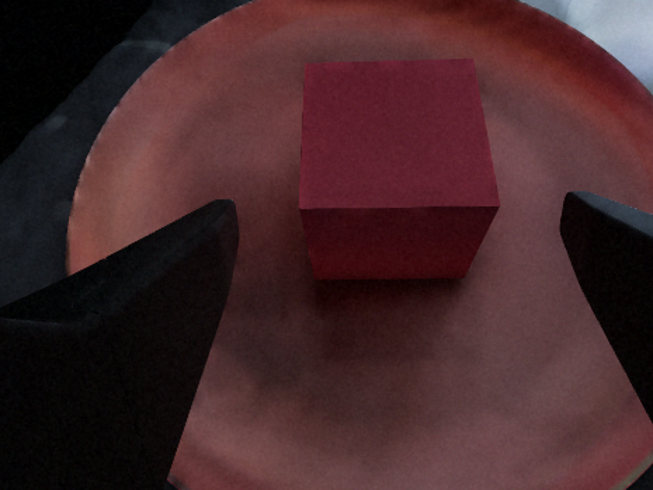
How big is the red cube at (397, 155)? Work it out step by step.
Physical size ≈ 6.8 cm
Endpoints: (395, 60), (401, 279)
Size in the image = √((401 - 395)² + (279 - 60)²) = 219 px
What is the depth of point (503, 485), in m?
0.130
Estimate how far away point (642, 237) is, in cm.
8.3
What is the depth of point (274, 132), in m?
0.200
